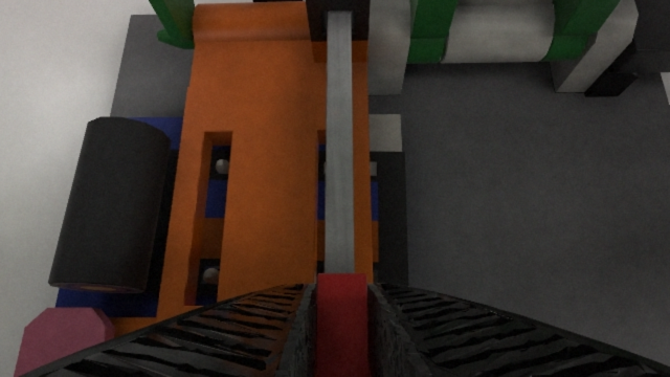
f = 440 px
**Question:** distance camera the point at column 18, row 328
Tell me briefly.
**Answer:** 6 inches from the camera.

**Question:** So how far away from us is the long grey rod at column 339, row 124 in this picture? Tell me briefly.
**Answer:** It's roughly 4 inches from the lens.

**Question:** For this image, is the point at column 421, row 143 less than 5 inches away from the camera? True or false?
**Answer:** False.

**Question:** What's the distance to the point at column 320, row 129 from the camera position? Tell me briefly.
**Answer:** I'd estimate 5 inches.

